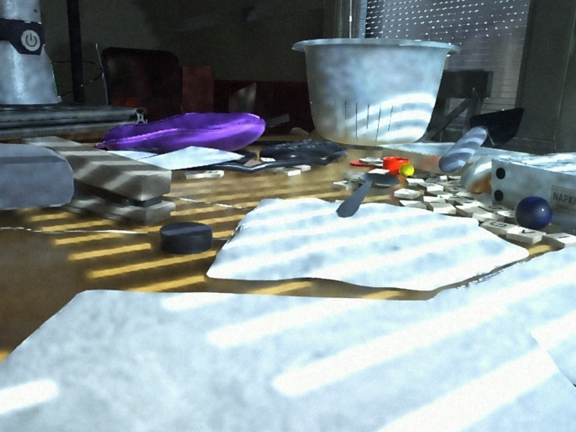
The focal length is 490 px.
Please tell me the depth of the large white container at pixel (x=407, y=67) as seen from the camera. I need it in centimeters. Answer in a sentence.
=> From the lens, the large white container at pixel (x=407, y=67) is about 69.9 centimeters away.
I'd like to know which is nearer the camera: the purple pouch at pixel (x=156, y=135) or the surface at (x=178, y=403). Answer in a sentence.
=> Of the purple pouch at pixel (x=156, y=135) and the surface at (x=178, y=403), the camera is closer to the surface at (x=178, y=403).
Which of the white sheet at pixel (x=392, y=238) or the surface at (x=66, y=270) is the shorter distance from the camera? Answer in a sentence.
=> Looking at the white sheet at pixel (x=392, y=238) and the surface at (x=66, y=270), the camera sits closer to the surface at (x=66, y=270).
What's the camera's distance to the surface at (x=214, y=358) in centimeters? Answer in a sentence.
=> The camera sees the surface at (x=214, y=358) at a depth of 14.2 centimeters.
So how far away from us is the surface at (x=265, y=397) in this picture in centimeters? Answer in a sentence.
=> From the look of it, the surface at (x=265, y=397) is 12.3 centimeters from the camera.
